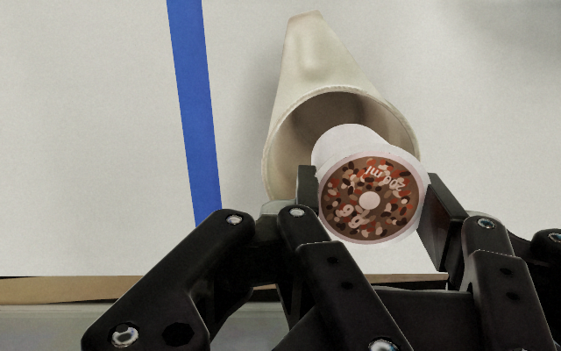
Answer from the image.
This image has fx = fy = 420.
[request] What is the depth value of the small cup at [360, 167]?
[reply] That's 15.2 centimeters.
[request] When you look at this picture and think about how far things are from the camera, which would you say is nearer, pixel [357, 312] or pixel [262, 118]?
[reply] Closer: pixel [357, 312]
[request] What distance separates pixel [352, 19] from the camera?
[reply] Looks like 28.0 centimeters.
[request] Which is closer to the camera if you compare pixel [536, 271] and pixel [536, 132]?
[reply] Looks like pixel [536, 271].
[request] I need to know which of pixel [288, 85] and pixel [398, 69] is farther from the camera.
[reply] I think pixel [398, 69].
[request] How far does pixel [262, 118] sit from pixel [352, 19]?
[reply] About 9.3 centimeters, straight-line.
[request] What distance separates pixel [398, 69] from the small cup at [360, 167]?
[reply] Looks like 16.5 centimeters.
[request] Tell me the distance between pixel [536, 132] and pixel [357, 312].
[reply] 28.8 centimeters or so.
